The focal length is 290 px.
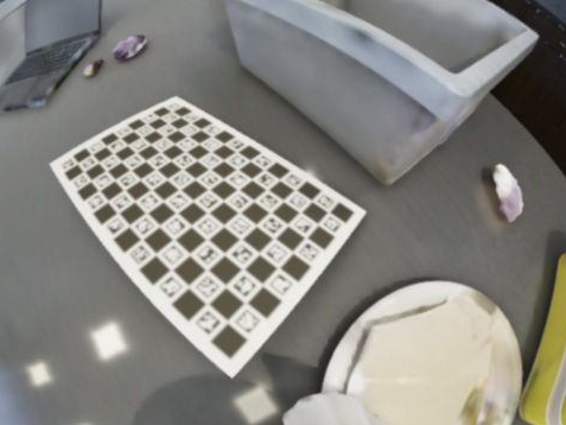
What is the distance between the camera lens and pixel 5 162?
13.41 inches

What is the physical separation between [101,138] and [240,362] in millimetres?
293

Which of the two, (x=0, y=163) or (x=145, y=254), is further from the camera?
(x=0, y=163)

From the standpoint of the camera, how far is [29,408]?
0.18 m

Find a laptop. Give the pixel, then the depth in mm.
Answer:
(70, 37), 487 mm

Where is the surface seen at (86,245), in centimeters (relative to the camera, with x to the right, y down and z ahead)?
(-22.7, 3.8, 27.4)

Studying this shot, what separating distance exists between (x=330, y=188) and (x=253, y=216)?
0.09m

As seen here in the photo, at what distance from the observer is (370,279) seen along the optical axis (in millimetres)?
256

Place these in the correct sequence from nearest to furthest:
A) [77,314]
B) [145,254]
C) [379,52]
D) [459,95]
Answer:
[459,95] < [379,52] < [145,254] < [77,314]

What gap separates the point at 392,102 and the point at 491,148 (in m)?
0.24

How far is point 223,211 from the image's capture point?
0.25m

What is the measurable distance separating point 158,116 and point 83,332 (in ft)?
0.90

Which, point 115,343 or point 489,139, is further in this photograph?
point 489,139

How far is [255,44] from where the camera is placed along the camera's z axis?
1.039 ft

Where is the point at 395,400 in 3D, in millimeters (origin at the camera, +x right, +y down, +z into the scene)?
(93, 155, 187)

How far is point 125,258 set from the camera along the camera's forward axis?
20.5 centimetres

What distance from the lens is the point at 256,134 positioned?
1.093 feet

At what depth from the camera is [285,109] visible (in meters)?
0.35
